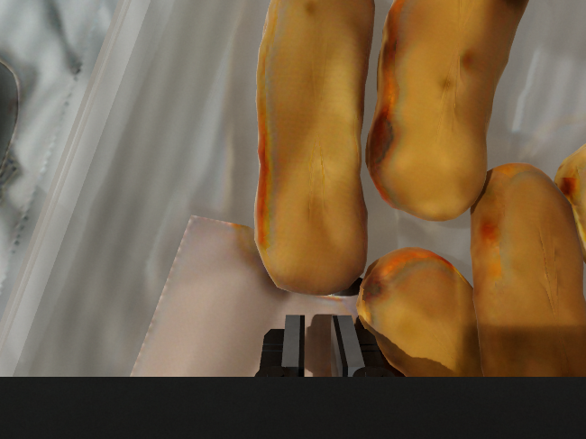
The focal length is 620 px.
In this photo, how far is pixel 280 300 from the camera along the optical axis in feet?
0.77

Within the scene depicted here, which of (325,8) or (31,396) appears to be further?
(325,8)

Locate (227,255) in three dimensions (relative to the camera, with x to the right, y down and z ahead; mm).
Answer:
(-25, 13, 232)

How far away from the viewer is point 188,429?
0.155 ft

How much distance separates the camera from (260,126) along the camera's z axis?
212 millimetres

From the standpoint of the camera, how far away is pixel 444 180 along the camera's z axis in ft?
0.69

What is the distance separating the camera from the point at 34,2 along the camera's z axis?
8.61 inches

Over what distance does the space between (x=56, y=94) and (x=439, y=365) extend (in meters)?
0.17

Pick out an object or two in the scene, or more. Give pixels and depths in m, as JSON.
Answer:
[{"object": "golden elongated snack", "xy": [328, 115], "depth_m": 0.208}]

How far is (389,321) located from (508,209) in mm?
56

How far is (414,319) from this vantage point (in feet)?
0.70

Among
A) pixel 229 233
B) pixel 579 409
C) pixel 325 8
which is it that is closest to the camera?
pixel 579 409

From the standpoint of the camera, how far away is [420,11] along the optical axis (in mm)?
209

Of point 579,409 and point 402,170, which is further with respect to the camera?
point 402,170

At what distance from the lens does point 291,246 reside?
0.21 meters

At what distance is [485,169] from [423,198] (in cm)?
2.5

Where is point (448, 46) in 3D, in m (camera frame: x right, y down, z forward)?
(0.053, -0.059, 0.209)

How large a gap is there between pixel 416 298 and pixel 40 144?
0.14 metres
